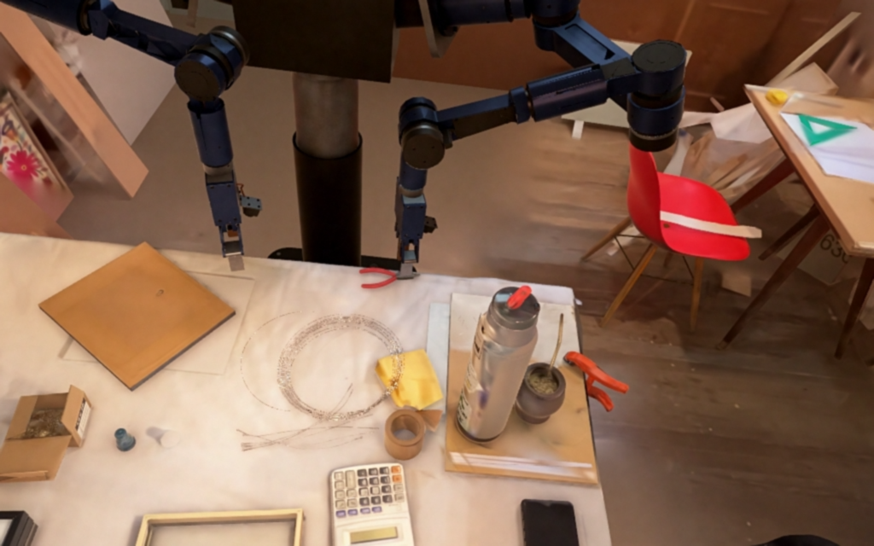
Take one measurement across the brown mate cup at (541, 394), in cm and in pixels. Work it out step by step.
Physical size: about 10.1 cm
Edge pixels: (530, 423), (551, 368)
Size in pixels = sqrt((551 - 530)^2 + (423 - 368)^2) = 59 px
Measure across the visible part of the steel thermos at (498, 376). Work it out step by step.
Physical size: about 7.9 cm
Edge pixels: (467, 366), (520, 384)
Size in pixels = sqrt((520 - 467)^2 + (384 - 366)^2) = 56 px
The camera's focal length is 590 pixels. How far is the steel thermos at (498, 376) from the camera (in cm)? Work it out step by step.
Depth = focal length * physical size / size in pixels = 590 * 7.9 / 56 = 83.2 cm
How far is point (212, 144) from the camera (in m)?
0.825
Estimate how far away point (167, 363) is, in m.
0.992
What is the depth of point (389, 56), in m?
1.100
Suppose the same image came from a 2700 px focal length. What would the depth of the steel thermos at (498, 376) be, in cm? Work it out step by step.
Depth = focal length * physical size / size in pixels = 2700 * 7.9 / 56 = 380.9 cm
